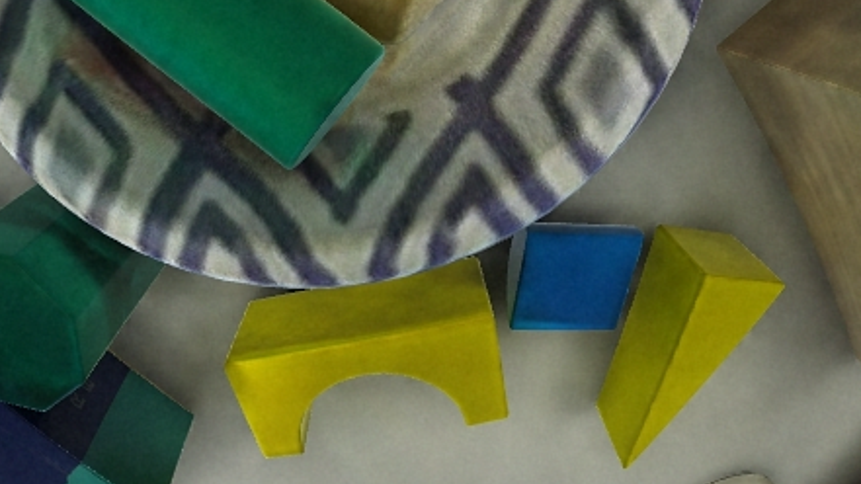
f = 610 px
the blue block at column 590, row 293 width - 3.1 cm.
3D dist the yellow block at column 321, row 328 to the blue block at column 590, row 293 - 6.4 cm.
